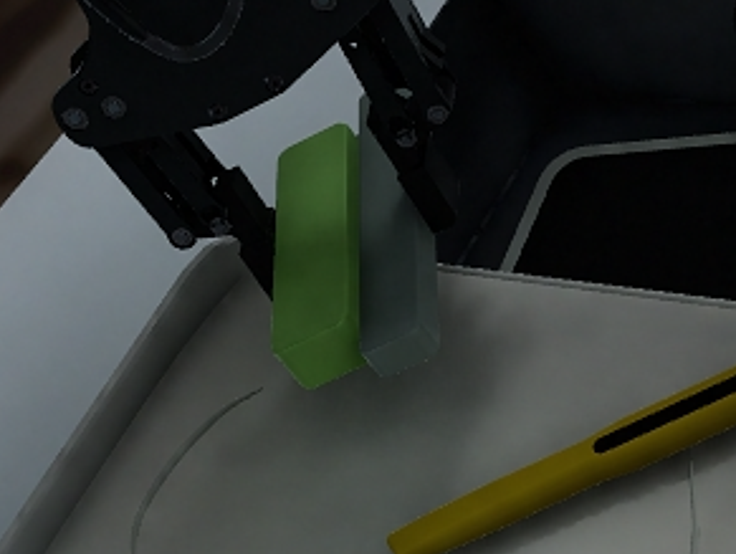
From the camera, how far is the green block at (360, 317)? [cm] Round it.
62 cm
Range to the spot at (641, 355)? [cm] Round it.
61 cm
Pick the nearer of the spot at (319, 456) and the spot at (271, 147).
the spot at (319, 456)
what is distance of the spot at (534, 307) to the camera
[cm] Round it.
64 cm
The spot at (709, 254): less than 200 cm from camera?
yes
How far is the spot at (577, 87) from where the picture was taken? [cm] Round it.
79 cm
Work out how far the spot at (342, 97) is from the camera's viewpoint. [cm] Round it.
88 cm
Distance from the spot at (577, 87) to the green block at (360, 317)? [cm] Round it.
20 cm
